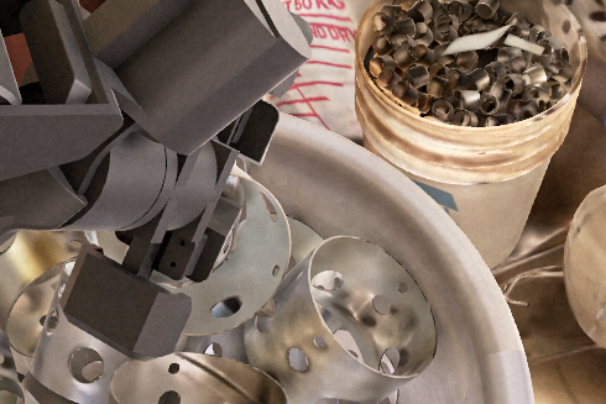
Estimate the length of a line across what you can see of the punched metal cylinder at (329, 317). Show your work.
Physical span ≈ 9.8 cm
Opposite edges: (290, 269), (389, 393)
Span in pixels = √((389 - 290)² + (393 - 269)²) = 159 px
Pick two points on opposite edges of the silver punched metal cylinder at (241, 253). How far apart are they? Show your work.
Physical span ≈ 9.7 cm
Opposite edges: (197, 335), (273, 195)
Span in pixels = √((273 - 197)² + (335 - 195)²) = 159 px
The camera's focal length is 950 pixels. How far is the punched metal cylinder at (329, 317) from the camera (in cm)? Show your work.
Depth = focal length · physical span / span in pixels = 950 · 9.8 / 159 = 58.6 cm
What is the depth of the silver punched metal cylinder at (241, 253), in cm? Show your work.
Depth = focal length · physical span / span in pixels = 950 · 9.7 / 159 = 58.0 cm
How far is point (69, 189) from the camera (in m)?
0.348
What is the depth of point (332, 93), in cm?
144.5
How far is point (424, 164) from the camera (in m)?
1.200
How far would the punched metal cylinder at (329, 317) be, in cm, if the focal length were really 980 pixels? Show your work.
Depth = focal length · physical span / span in pixels = 980 · 9.8 / 159 = 60.4 cm
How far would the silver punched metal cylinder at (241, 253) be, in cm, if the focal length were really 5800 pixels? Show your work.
Depth = focal length · physical span / span in pixels = 5800 · 9.7 / 159 = 353.8 cm
